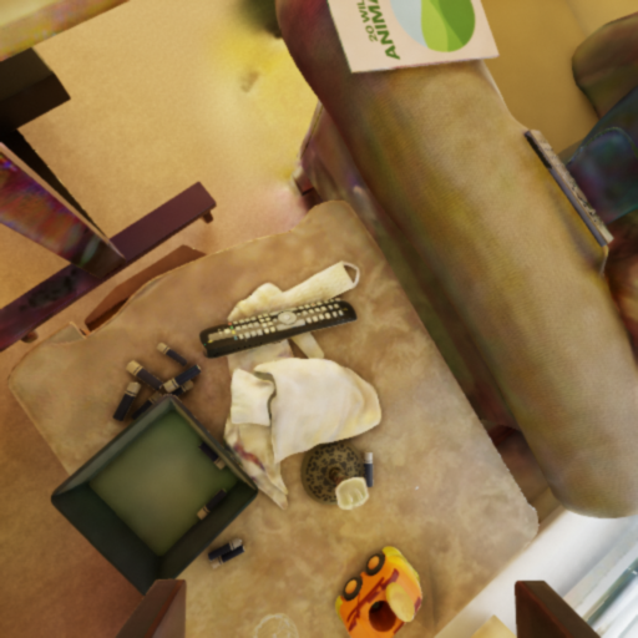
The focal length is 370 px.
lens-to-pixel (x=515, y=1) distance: 0.86 m.
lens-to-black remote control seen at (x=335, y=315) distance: 0.53 m.
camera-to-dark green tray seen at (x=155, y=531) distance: 0.48 m.
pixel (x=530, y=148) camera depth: 0.50 m.
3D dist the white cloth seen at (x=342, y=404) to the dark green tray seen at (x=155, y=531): 0.29 m.
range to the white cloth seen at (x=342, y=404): 0.53 m.
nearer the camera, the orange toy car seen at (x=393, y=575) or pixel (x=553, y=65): The orange toy car seen at (x=393, y=575).
